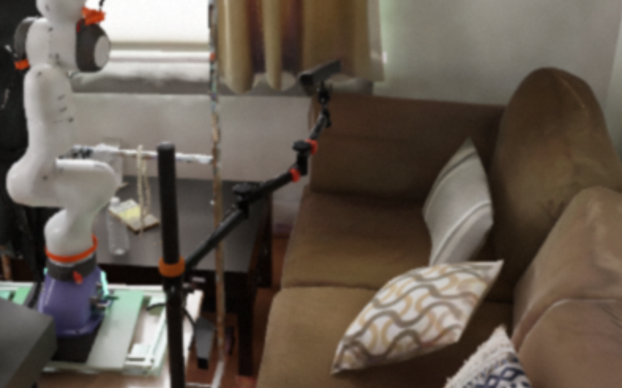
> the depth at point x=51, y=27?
approximately 2.30 meters
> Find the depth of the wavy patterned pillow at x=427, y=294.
approximately 2.81 meters
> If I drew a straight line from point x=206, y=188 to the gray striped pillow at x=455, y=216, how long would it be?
approximately 0.94 meters
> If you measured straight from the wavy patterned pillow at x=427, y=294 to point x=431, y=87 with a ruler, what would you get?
approximately 1.36 meters
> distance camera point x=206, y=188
approximately 3.74 meters
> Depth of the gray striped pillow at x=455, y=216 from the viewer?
approximately 3.25 meters
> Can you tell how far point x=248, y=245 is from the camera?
approximately 3.44 meters
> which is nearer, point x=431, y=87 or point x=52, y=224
point x=52, y=224
